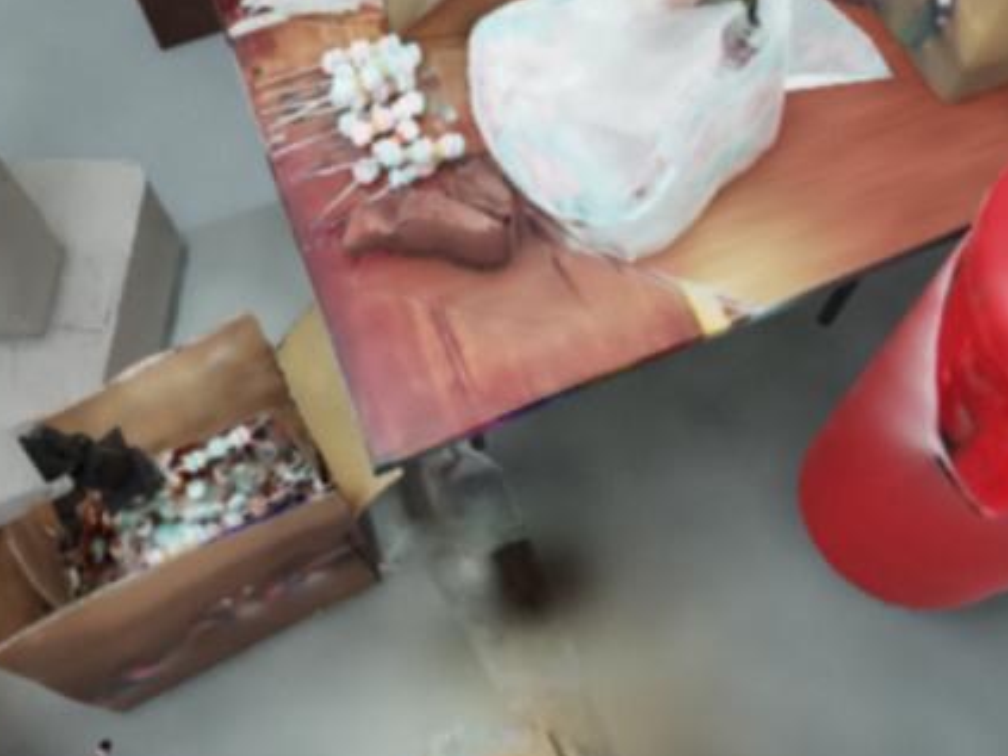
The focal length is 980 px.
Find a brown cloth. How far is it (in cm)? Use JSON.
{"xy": [453, 220], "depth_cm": 103.5}
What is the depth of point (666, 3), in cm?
101.1
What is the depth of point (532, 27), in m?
1.065
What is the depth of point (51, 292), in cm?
153.7
